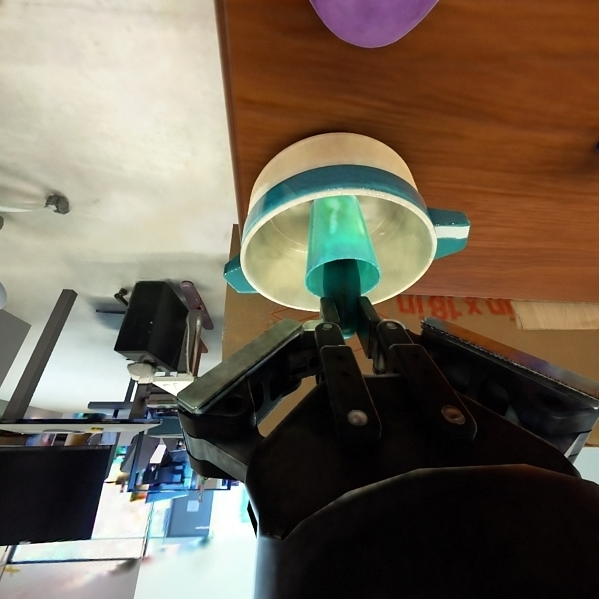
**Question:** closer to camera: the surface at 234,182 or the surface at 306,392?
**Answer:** The surface at 234,182

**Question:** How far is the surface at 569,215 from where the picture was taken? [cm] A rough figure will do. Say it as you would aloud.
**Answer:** Twenty-three centimetres

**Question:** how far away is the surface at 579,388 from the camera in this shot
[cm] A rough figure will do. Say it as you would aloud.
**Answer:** Eight centimetres

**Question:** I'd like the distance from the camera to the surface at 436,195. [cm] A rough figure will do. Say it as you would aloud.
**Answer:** Twenty-one centimetres

